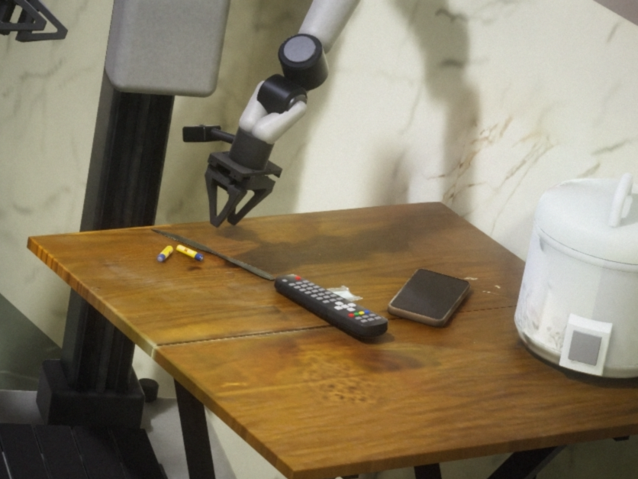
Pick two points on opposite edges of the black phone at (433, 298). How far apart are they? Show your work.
True size ~ 8.7 cm
Endpoints: (400, 289), (457, 306)
Size in the image = sqrt((457 - 400)**2 + (306 - 289)**2) = 59 px
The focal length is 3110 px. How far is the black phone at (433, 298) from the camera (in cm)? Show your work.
Depth = focal length * true size / size in the image = 3110 * 8.7 / 59 = 458.6 cm
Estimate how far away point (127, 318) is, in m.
4.260
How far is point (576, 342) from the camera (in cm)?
427.5
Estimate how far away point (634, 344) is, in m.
4.288
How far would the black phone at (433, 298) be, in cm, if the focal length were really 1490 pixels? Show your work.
Depth = focal length * true size / size in the image = 1490 * 8.7 / 59 = 219.7 cm
